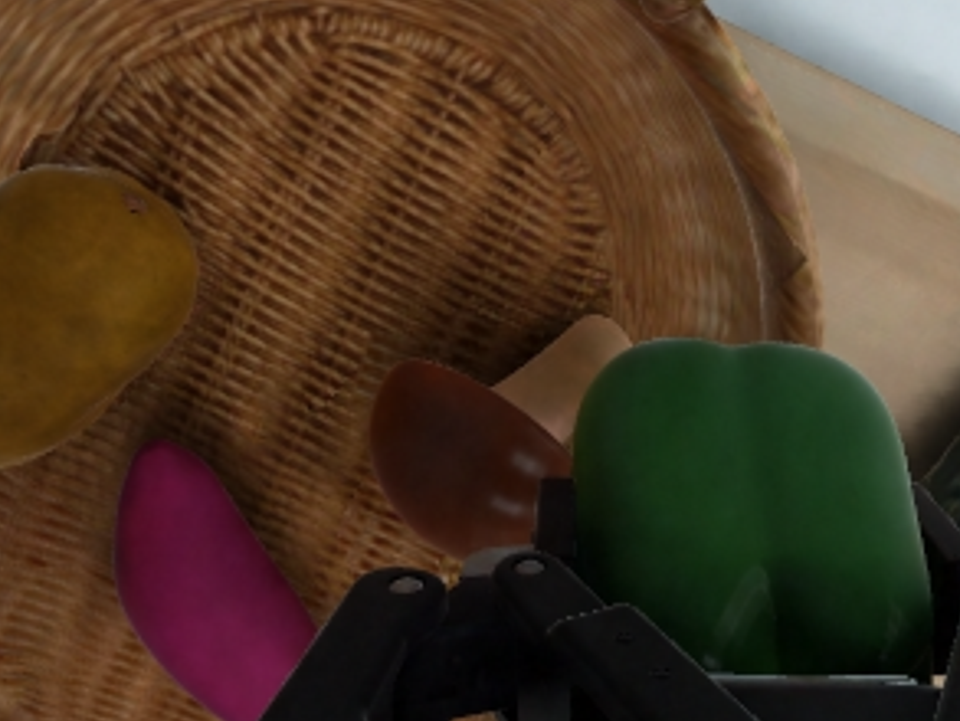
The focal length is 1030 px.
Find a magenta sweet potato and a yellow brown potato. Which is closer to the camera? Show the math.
Magenta sweet potato: pixel (191, 526), depth: about 29.9 cm
Yellow brown potato: pixel (8, 280), depth: about 25.2 cm
Compare the depths: 25.2 < 29.9
Closer: yellow brown potato
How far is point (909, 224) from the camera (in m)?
0.325
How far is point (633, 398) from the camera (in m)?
0.188
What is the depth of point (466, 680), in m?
0.156
